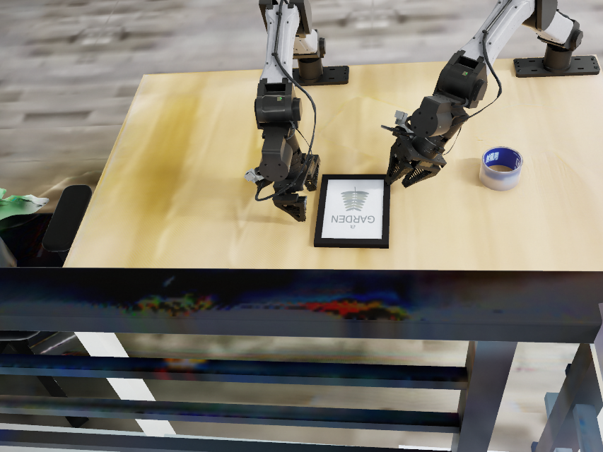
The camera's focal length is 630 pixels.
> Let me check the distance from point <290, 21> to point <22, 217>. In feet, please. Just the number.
3.8
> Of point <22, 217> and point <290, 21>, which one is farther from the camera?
point <22, 217>
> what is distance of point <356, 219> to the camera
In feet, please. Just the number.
4.4
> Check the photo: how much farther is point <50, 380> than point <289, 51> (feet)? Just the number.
2.2
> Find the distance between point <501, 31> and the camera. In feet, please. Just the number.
3.9
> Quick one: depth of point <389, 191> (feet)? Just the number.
4.5
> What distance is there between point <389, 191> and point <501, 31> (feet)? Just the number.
1.3
